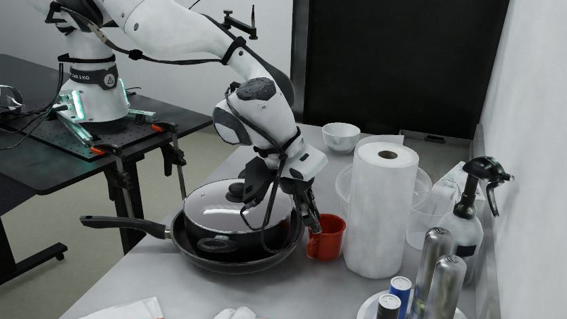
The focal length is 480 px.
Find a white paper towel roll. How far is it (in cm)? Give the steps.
Location: (378, 258)
Opposite edges: (372, 278), (388, 135)
Size in the image = √((388 − 372)² + (278 − 135)²) = 144 px
Physical size ≈ 32.5 cm
Depth = focal length × physical size / size in the image = 480 × 32.5 / 144 = 108.3 cm
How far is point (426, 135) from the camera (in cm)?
177.4
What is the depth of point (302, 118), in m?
1.943
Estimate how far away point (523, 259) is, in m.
0.766
